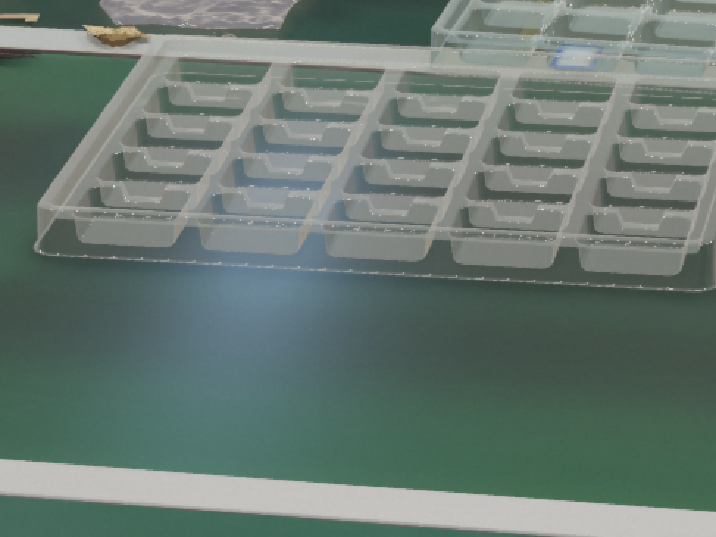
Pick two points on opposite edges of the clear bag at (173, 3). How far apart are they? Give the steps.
Real size ≈ 12.7 cm
Edge pixels: (101, 0), (289, 9)
Apparent size = √((289 - 101)² + (9 - 0)²) = 188 px
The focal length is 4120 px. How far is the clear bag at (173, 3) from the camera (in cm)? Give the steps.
Depth = focal length × real size / apparent size = 4120 × 12.7 / 188 = 278.3 cm
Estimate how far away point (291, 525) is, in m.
2.021
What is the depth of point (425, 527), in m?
2.019
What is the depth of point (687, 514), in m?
2.028
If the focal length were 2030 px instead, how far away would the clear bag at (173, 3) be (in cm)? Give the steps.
Depth = focal length × real size / apparent size = 2030 × 12.7 / 188 = 137.1 cm
